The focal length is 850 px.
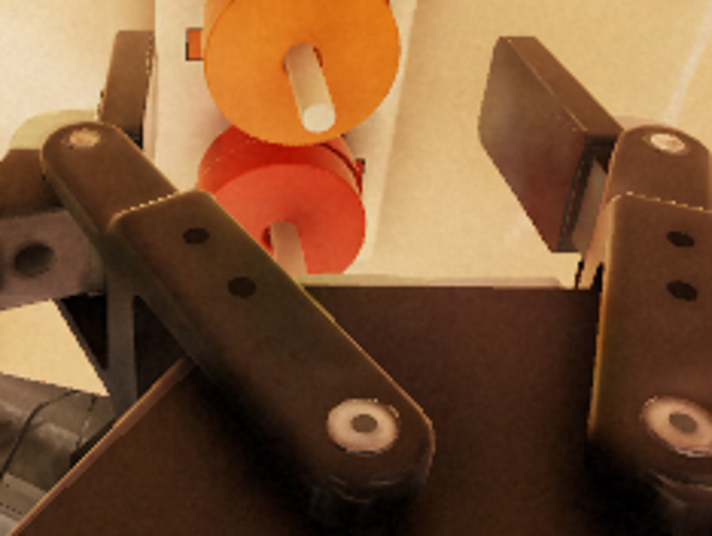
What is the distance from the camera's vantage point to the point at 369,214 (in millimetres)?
209

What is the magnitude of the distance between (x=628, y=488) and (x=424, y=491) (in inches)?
0.59

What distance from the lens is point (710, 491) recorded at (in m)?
0.070

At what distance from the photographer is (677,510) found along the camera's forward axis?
0.071 meters

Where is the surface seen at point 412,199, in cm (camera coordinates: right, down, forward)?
(1.3, -1.8, 22.3)

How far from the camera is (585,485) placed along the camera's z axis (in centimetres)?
7.7

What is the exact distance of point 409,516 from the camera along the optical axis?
0.234 feet

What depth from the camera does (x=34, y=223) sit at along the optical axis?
0.103 metres

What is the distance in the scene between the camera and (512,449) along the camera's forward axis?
7.9 centimetres

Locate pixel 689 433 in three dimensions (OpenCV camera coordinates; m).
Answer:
(0.025, 0.012, 0.073)

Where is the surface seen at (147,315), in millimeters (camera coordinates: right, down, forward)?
(-22, 5, 91)

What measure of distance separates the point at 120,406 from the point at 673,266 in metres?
0.063

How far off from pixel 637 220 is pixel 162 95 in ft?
0.363

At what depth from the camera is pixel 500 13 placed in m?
0.193

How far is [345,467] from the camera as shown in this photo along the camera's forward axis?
0.066 m
